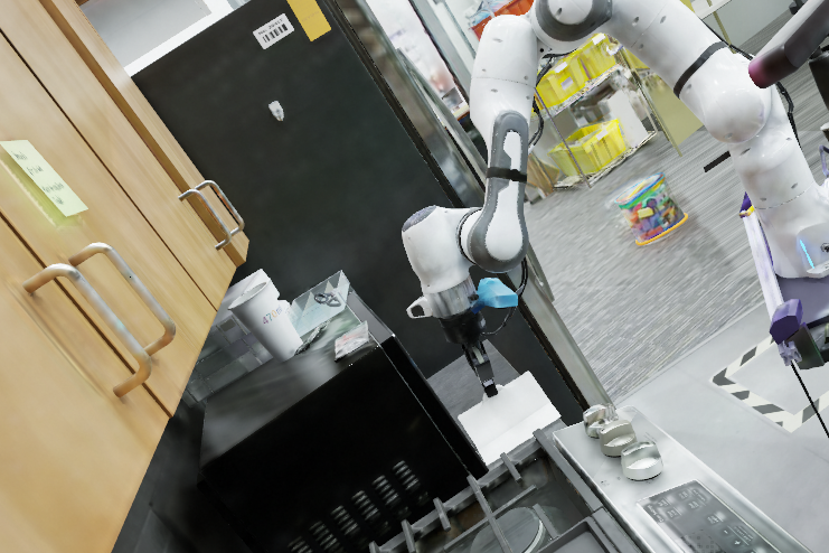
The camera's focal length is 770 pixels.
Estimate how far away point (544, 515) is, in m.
0.957
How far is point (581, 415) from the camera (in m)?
1.975
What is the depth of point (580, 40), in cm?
125.7
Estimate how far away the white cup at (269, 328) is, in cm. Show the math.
Actual span ~ 15.1 cm
Endpoints: (245, 292), (289, 358)
Span in the image = sqrt((289 - 245)**2 + (358 - 292)**2) = 79 px
Depth = focal length * actual span / span in the image = 770 * 15.1 / 79 = 147.2 cm
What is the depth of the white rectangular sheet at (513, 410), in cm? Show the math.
Actual span ~ 15.6 cm
Endpoints: (472, 438), (543, 392)
Span in the image = sqrt((543 - 472)**2 + (438 - 392)**2) = 85 px
Depth = focal length * actual span / span in the image = 770 * 15.6 / 85 = 141.3 cm
